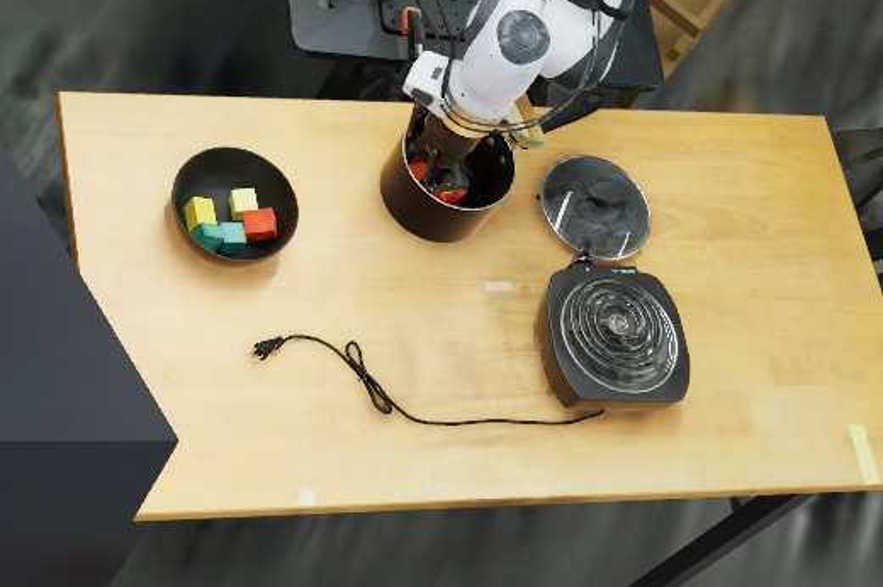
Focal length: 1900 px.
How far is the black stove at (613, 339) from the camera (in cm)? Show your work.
Actual size ≈ 20.6 cm
Opposite edges: (613, 264), (613, 410)
Apparent size = 410 - 264 = 146 px
Depth = focal length * actual size / apparent size = 1900 * 20.6 / 146 = 268.1 cm
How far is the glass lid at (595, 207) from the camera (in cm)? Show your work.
Actual size ≈ 17.0 cm
Opposite edges: (552, 164), (638, 250)
Apparent size = sqrt((638 - 552)^2 + (250 - 164)^2) = 122 px
Depth = focal length * actual size / apparent size = 1900 * 17.0 / 122 = 264.8 cm
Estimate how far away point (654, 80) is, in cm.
286.0
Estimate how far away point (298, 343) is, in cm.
246.7
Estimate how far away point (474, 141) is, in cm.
242.5
